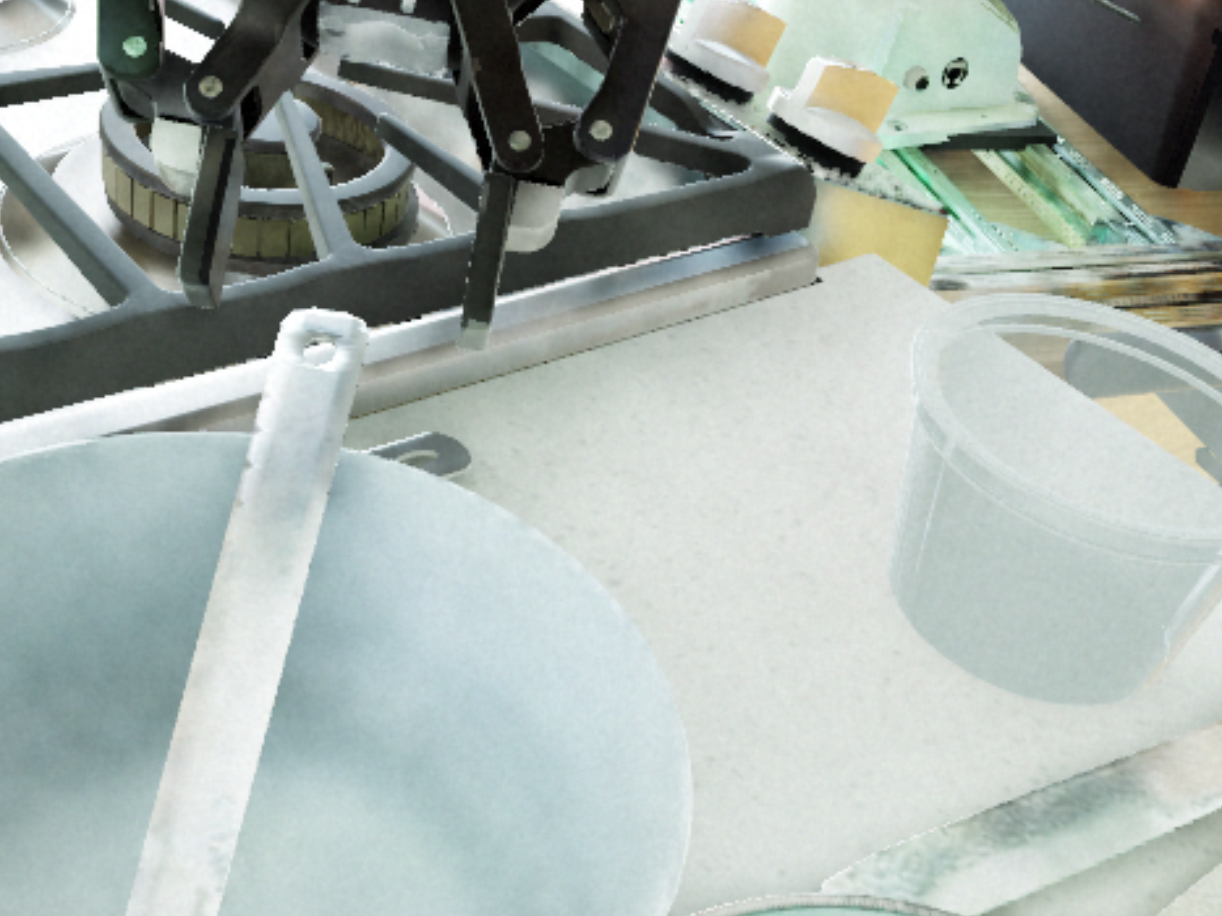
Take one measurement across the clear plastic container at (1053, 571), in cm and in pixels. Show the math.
Real span ≈ 12.1 cm
Edge pixels: (1084, 706), (1127, 311)
Apparent span = √((1127 - 1084)² + (706 - 311)²) = 397 px
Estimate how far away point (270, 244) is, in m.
0.567
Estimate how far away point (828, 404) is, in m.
0.545
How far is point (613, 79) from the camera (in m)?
0.377
